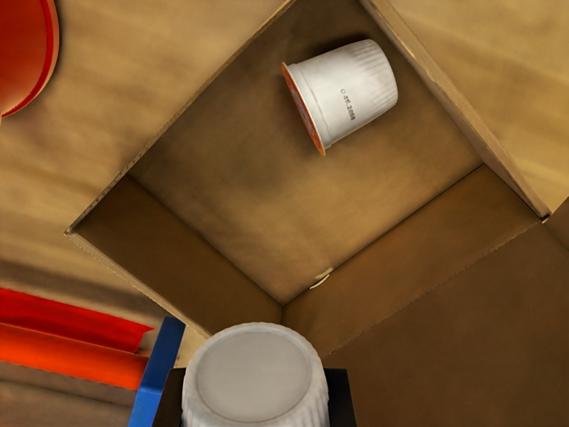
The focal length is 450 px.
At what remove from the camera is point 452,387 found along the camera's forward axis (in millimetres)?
186

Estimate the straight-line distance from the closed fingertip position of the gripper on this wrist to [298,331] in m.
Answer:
0.15

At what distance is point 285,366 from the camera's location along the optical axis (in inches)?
4.45

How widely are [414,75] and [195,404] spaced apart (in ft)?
0.66

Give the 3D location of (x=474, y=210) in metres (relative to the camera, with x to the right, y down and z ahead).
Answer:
(0.102, -0.002, 0.241)

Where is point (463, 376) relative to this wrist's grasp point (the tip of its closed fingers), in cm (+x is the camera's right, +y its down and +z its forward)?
(8.1, 1.6, 5.4)

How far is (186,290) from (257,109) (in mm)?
108

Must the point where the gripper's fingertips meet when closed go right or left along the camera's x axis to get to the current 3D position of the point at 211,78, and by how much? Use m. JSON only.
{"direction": "left", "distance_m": 0.022}

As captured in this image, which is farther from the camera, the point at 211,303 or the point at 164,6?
the point at 211,303

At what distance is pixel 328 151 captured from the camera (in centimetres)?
26.1

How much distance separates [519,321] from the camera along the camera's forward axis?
18.3 centimetres

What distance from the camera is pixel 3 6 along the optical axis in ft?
0.62

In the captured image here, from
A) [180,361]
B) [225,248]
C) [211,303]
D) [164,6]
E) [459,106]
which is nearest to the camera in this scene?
[459,106]

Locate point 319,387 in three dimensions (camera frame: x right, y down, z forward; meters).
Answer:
(0.008, 0.042, 0.107)

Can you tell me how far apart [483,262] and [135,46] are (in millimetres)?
209

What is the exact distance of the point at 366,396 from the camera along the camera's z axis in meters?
0.21

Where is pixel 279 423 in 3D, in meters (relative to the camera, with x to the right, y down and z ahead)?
(-0.001, 0.046, 0.099)

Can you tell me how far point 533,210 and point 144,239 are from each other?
0.650ft

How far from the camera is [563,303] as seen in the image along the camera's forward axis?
175 mm

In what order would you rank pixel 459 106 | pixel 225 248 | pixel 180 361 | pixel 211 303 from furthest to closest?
1. pixel 180 361
2. pixel 225 248
3. pixel 211 303
4. pixel 459 106

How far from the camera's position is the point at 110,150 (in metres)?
0.27

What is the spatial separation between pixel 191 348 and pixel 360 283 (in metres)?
0.15

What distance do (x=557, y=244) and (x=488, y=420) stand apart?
8.0cm

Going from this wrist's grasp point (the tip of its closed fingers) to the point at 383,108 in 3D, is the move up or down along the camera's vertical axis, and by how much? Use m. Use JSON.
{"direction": "up", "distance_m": 0.103}

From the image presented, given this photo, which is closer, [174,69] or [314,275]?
[174,69]

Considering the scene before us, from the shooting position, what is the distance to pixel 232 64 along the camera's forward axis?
0.785 ft
